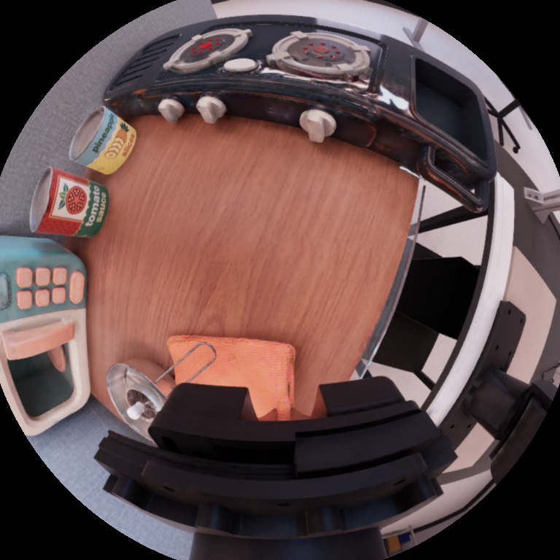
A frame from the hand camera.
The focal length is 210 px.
The forward offset of the dark toy stove at (258, 73) from the gripper's fingertips along the tool axis is 2.9 cm.
Taken left-right from the claw, the tomato sauce can at (74, 194) is located 19.6 cm left.
The TCP must translate sideways to align with the dark toy stove at (258, 73), by 1.8 cm left.
Counting only the direction the gripper points, the tomato sauce can at (74, 194) is ahead of the jaw tips by 2.4 cm.
Pointing the TCP at the tomato sauce can at (74, 194) means moving it in the image up.
In the gripper's frame, the dark toy stove at (258, 73) sits relative to its pointing line, up or down, at 25.7 cm up.
